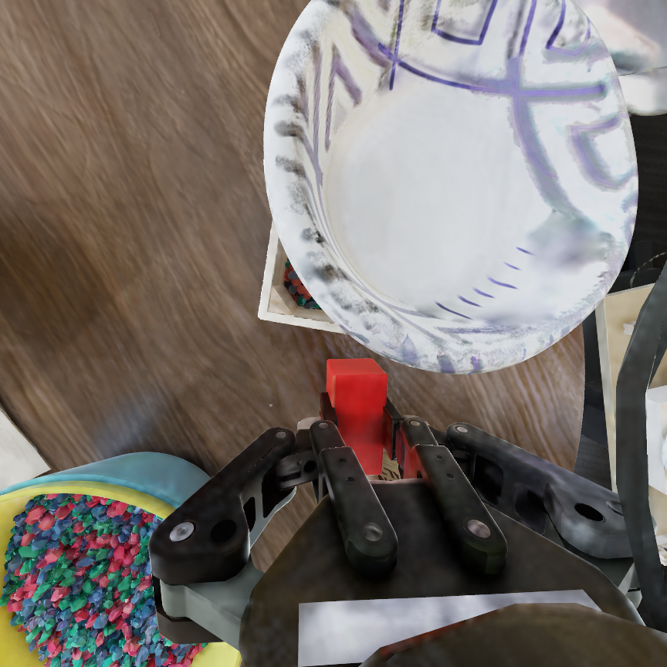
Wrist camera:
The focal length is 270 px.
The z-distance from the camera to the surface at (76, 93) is 15.5 centimetres.
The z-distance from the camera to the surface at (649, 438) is 57.4 centimetres.
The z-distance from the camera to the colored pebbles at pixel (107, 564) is 18.2 centimetres.
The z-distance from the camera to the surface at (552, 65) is 11.1 centimetres.
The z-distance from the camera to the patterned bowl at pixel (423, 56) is 11.2 centimetres.
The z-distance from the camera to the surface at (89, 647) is 16.6 centimetres.
